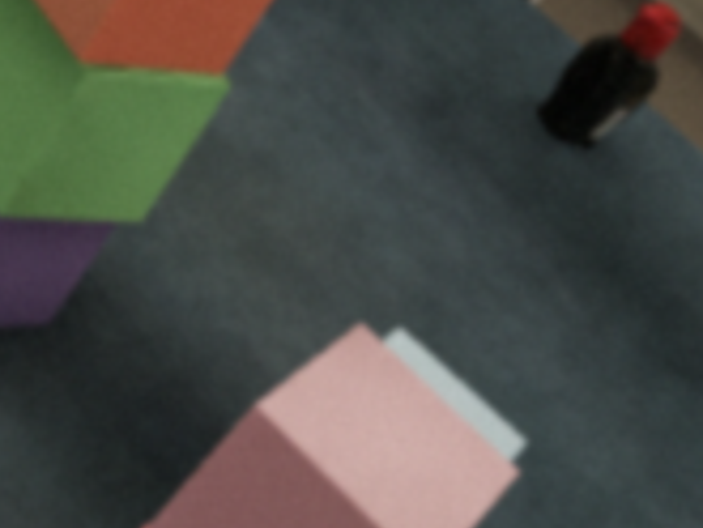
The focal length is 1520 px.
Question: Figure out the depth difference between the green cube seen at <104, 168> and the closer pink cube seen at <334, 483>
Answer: about 11.8 centimeters

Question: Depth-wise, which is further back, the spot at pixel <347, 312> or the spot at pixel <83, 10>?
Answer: the spot at pixel <347, 312>

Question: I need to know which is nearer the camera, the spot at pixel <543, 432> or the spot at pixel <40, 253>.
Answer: the spot at pixel <40, 253>

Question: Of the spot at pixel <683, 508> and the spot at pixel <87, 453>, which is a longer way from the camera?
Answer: the spot at pixel <683, 508>

